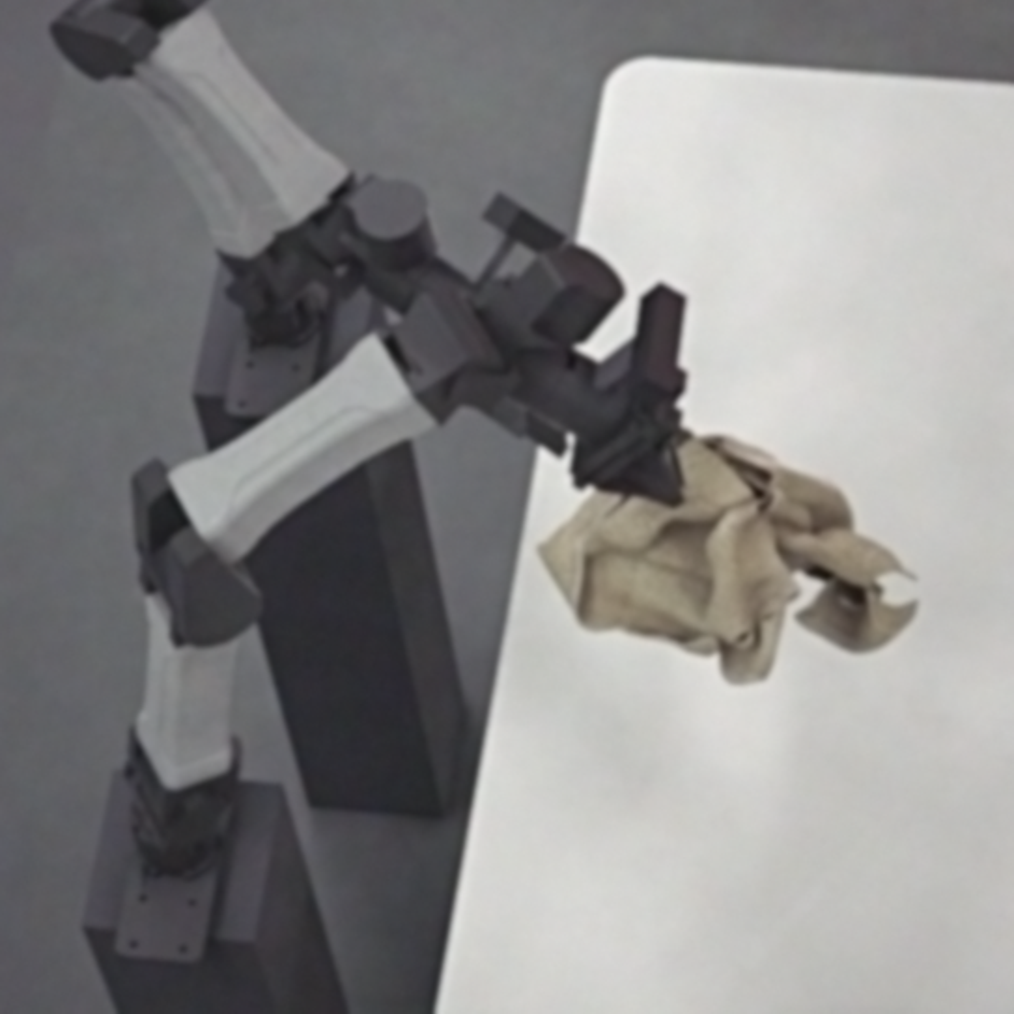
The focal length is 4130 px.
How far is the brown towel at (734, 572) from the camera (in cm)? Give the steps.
Real size ≈ 18.2 cm
Edge pixels: (659, 640), (835, 483)
Size in pixels = √((835 − 659)² + (640 − 483)²) = 236 px
Distance from the camera = focal length × real size / size in pixels = 4130 × 18.2 / 236 = 318.5 cm
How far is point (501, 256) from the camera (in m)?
3.246
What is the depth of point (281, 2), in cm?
474.1
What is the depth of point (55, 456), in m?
4.443
